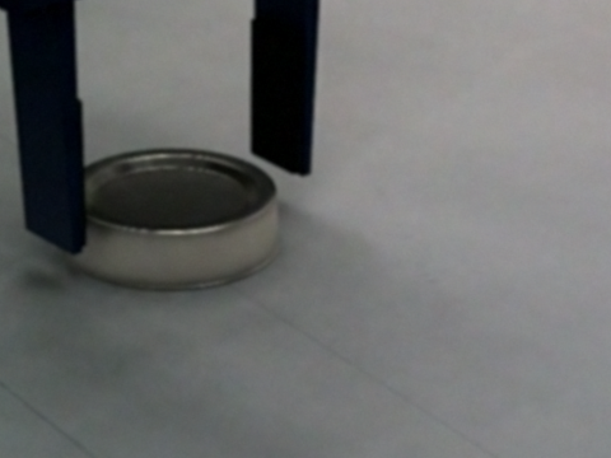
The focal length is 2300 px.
**Can you tell how far the silver metal lid at <214, 195> is from the camera? Tell me briefly.**
About 77.2 centimeters.

**Which one is closer up, point <134, 342> or point <368, 51>? Tell me briefly.**
Going with point <134, 342>.

**For this image, determine the depth of point <427, 238>. Tell me briefly.**
78.1 centimeters from the camera.

**How far away from the viewer does point <577, 340> sit? Tell me briefly.**
It's roughly 71.5 centimeters from the lens.

**quick q: point <88, 358> under 30 centimeters from the cam?**
No

**Please determine how far apart point <368, 51> and the silver metal lid at <214, 195> are. Tell me briefly.**
About 19.3 centimeters, straight-line.

**How far from the camera would you say point <252, 185> is? Tell me briefly.**
The camera is 77.3 centimeters from point <252, 185>.

**Please report the distance between the lens and point <19, 298>. Tell me briefly.**
Depth: 73.7 centimeters.

